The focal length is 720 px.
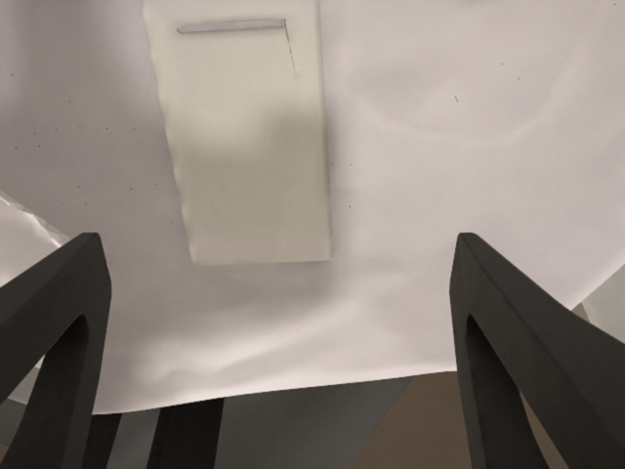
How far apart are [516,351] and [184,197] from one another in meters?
0.133

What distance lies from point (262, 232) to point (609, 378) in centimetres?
14.6

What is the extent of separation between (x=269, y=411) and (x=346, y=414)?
98 mm

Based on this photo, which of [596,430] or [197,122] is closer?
[596,430]

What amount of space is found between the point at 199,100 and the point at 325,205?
0.154ft

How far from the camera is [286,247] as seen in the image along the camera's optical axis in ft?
0.713

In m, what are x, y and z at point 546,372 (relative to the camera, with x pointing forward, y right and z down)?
(0.083, 0.027, 0.016)

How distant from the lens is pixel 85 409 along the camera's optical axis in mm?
119

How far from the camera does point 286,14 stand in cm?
17.6

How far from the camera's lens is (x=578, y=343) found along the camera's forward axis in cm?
8.5

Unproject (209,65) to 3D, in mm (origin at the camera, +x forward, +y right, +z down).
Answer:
(184, -26, -43)

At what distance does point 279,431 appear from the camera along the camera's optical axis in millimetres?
940

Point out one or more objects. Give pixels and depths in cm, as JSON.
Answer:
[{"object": "flat off-white rectangle", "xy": [238, 137], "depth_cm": 19.6}]

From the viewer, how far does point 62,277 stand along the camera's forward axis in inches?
4.23

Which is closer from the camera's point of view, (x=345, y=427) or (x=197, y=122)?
(x=197, y=122)

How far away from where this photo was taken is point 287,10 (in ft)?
0.575

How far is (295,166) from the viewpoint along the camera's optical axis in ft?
0.659

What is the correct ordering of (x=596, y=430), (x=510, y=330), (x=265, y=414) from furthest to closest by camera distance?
(x=265, y=414) > (x=510, y=330) > (x=596, y=430)
